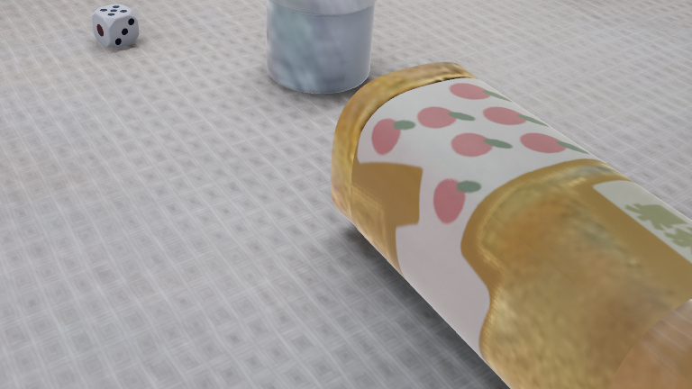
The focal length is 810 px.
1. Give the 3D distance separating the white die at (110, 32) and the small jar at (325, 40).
~110 millimeters
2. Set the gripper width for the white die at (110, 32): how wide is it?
~22 millimeters
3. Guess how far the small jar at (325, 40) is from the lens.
~348 millimeters
